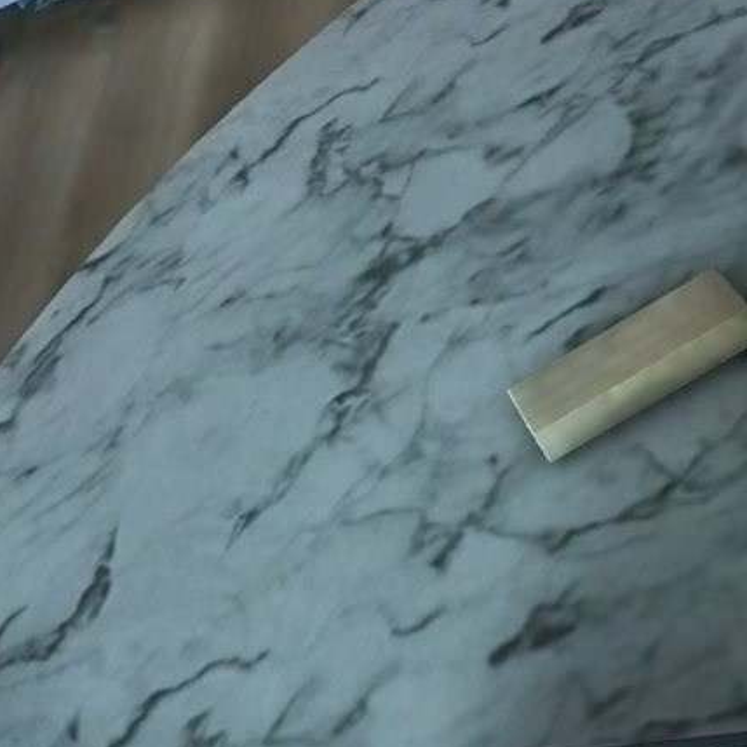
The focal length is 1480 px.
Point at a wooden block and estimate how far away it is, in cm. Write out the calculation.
Location: (695, 312)
Opposite edges: (614, 325), (658, 400)
Apparent span = √((658 − 614)² + (400 − 325)²) = 87 px
True span ≈ 2.8 cm
Distance = focal length × true span ÷ apparent span = 1480 × 2.8 ÷ 87 = 47.6 cm
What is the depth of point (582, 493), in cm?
45.1
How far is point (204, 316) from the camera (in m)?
0.612
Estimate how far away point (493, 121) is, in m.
0.598
